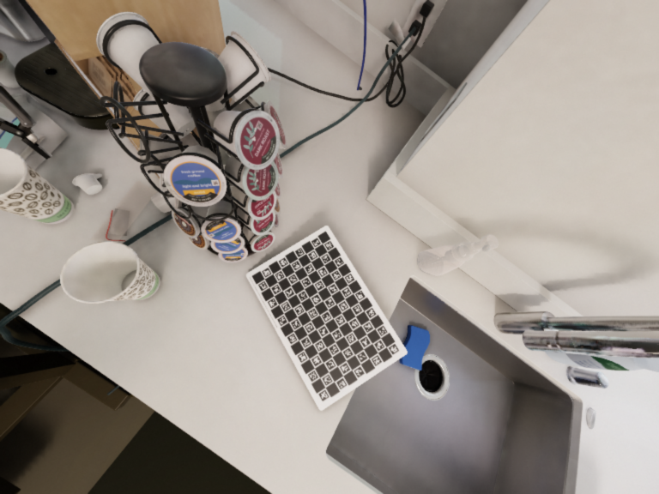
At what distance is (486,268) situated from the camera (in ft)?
1.833

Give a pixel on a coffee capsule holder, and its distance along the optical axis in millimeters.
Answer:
(184, 62), 191 millimeters

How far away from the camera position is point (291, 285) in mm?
466

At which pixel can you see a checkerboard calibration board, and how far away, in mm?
(301,294), 463 mm

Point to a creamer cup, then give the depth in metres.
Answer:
(90, 187), 0.433 metres

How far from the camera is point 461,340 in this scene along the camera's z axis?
2.366 feet

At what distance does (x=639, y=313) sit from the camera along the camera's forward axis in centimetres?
45.3

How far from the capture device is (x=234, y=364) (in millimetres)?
423

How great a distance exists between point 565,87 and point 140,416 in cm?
164.2

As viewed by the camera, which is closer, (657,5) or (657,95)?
(657,5)

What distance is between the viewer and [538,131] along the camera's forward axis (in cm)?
32.5

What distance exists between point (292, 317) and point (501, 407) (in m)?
0.738

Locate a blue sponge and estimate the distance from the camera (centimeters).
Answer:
(414, 358), 66.8 centimeters

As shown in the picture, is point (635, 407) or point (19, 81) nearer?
point (19, 81)

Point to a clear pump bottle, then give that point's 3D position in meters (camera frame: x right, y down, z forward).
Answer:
[450,256], at (0.264, 0.022, 0.503)

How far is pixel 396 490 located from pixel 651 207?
0.758 meters

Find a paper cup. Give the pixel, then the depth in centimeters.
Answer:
(31,189), 34.9 centimeters

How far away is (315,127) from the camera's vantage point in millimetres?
645

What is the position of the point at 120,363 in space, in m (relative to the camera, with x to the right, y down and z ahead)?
(-0.350, 0.195, 0.384)

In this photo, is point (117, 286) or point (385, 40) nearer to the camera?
point (117, 286)

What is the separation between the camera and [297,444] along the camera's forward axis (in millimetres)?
410

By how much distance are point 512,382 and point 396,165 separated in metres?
0.785

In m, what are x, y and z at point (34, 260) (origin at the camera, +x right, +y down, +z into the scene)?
(-0.512, 0.023, 0.398)
